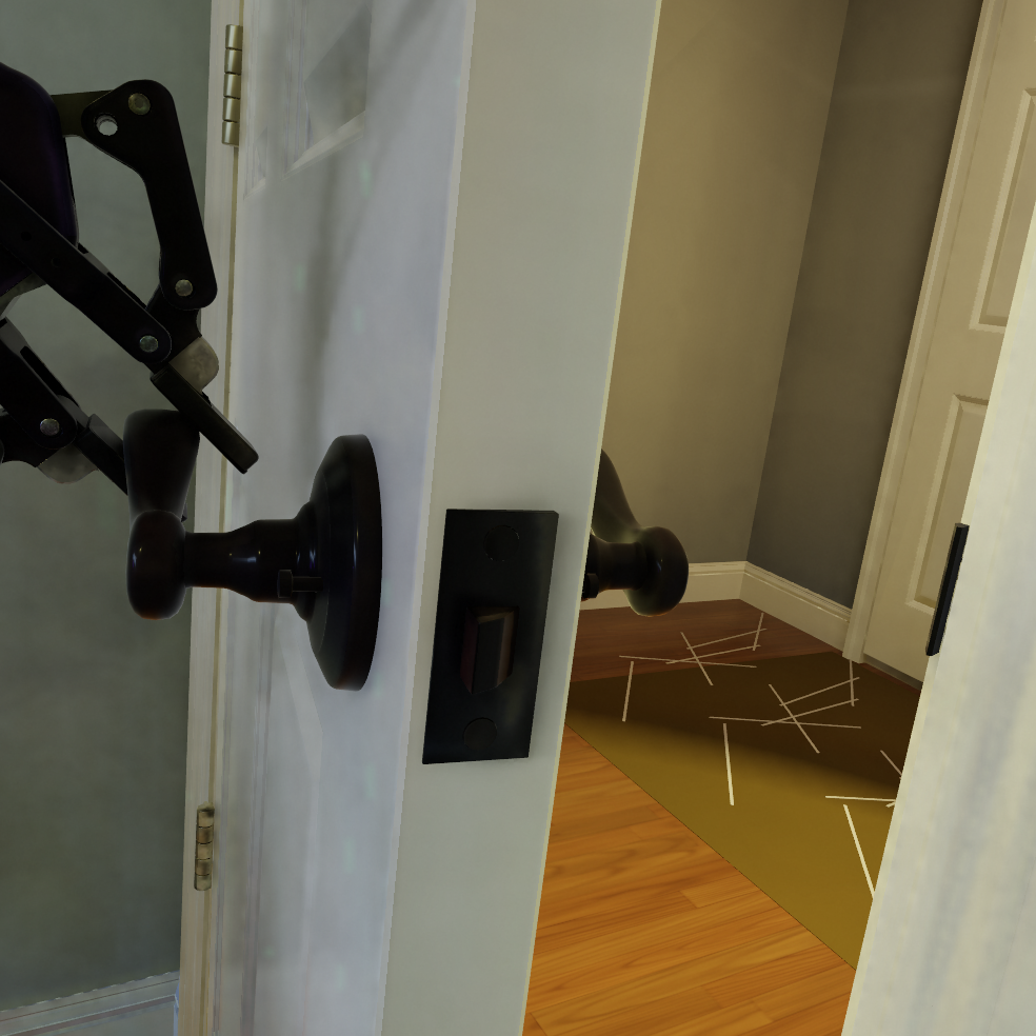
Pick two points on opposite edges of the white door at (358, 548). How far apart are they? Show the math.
Real size ≈ 14.2 cm
Edge pixels: (127, 551), (682, 544)
Size in the image = √((682 − 127)² + (551 − 544)²) = 555 px
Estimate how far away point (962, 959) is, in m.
0.245
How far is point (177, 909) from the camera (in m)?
1.145
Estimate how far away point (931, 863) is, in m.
0.254
